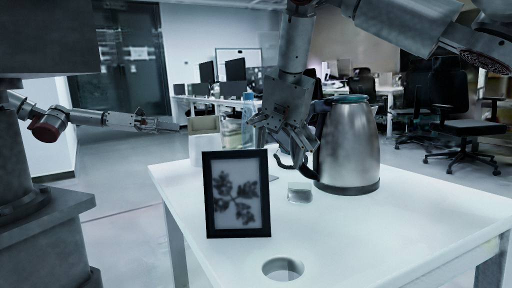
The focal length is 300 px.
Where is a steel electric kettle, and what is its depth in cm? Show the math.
Pixel: (355, 152)
Edge pixels: (339, 95), (339, 195)
Apparent size = 195 − 95 = 100 px
Actual size ≈ 22.1 cm
Distance from the camera = focal length × actual size / apparent size = 300 × 22.1 / 100 = 66.3 cm
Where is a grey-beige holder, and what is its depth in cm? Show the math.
Pixel: (200, 128)
Edge pixels: (187, 126), (219, 123)
Apparent size = √((219 − 187)² + (126 − 123)²) = 32 px
Actual size ≈ 10.2 cm
Distance from the camera = focal length × actual size / apparent size = 300 × 10.2 / 32 = 95.6 cm
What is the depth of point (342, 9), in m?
0.413
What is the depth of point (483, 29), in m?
0.337
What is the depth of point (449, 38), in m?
0.350
